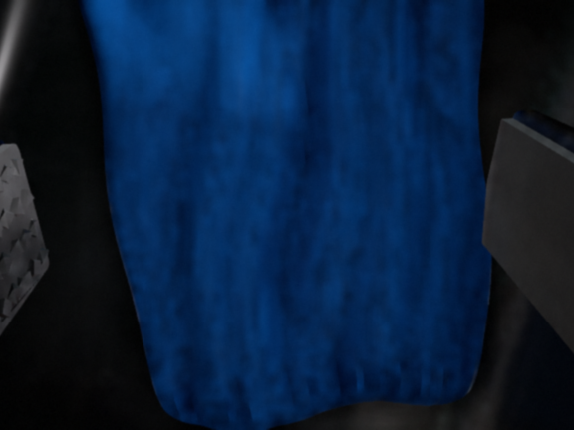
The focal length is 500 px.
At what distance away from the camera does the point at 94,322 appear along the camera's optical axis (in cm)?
24.8

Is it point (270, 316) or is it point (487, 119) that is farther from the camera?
point (487, 119)

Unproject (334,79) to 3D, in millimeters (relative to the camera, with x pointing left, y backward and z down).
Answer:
(-21, -225, -60)

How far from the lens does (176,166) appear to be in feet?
0.75

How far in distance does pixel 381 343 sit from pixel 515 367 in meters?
0.07

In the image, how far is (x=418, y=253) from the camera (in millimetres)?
229

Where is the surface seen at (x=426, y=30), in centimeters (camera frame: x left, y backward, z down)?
(-6.4, -23.8, -8.6)

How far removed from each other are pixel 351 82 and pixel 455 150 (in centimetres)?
5.9

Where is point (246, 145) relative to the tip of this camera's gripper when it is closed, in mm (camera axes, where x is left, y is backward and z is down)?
(13, -131, -27)

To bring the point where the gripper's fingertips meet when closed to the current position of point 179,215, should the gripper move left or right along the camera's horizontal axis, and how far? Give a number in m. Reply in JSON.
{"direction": "left", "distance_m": 0.044}

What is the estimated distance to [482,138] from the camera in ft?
0.85

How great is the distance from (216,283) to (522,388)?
0.495 feet

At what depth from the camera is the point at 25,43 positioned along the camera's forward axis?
0.24m

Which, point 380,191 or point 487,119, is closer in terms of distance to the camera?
point 380,191

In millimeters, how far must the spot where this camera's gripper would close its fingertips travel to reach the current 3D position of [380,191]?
141

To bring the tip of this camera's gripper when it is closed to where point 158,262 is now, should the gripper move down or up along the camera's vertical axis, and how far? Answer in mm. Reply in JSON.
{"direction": "down", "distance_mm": 25}

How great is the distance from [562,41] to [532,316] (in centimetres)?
13.7

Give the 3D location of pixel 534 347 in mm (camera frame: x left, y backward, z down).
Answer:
(-115, -241, 62)

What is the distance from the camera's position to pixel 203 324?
0.22m

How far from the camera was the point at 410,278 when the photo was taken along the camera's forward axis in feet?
0.75

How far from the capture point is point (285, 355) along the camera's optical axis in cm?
23.2

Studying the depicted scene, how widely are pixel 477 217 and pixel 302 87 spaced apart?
10.3cm

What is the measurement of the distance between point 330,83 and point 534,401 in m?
0.17

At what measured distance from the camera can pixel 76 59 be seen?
24.5cm
